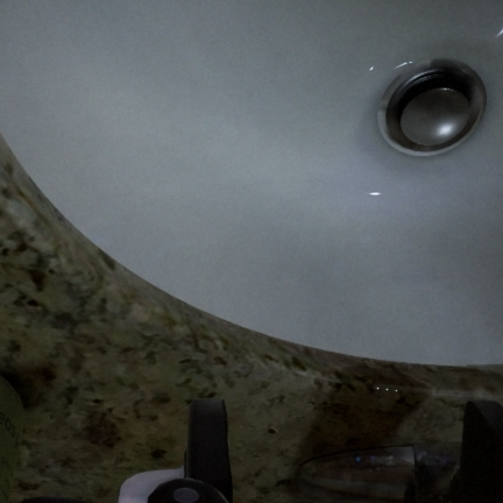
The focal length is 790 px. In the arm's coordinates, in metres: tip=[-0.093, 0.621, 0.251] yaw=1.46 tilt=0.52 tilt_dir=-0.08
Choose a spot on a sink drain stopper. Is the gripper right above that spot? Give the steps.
Sink drain stopper: pixel (427, 105)
Spot straight below the gripper: above the image
Error right in the image ~ 0.096 m
Error up in the image ~ -0.083 m
Image right, in the arm's axes = (cos(yaw), sin(yaw)) = (cos(1.46), sin(1.46)) = (0.111, 0.994)
Image up, in the arm's axes = (-sin(yaw), cos(yaw)) = (-0.994, 0.111)
Move = error right * image right + error up * image up = 0.096 * (0.111, 0.994) + (-0.083) * (-0.994, 0.111) = (0.093, 0.086) m
Goal = tip + move = (-0.093, 0.621) + (0.093, 0.086) = (0.000, 0.707) m
Length of the move = sqrt(0.093**2 + 0.086**2) = 0.127 m
Lined up (within 0.02 m)? 0.127 >= 0.02, so no
